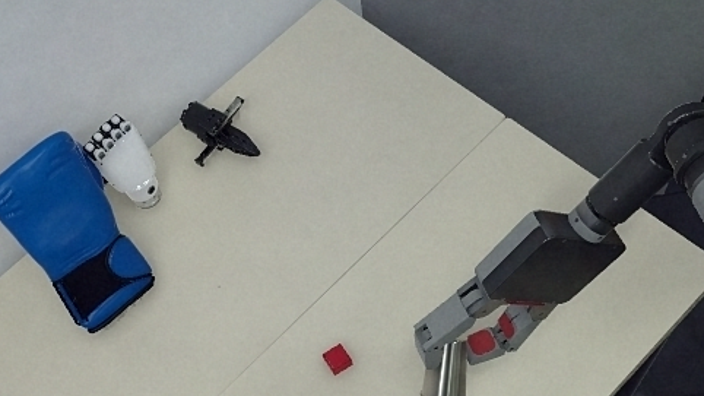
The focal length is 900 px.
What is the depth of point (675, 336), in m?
2.04
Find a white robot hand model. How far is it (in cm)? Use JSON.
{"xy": [123, 165], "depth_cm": 134.1}
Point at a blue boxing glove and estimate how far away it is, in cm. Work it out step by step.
Location: (44, 209)
Endpoints: (20, 157), (132, 303)
Apparent span = sqrt((132 - 20)^2 + (303 - 157)^2) = 184 px
True span ≈ 26.6 cm
Distance = focal length * true span / apparent span = 900 * 26.6 / 184 = 130.1 cm
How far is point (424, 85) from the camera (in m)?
1.47
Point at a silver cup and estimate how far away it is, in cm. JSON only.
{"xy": [450, 371], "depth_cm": 113.1}
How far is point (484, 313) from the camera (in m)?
1.05
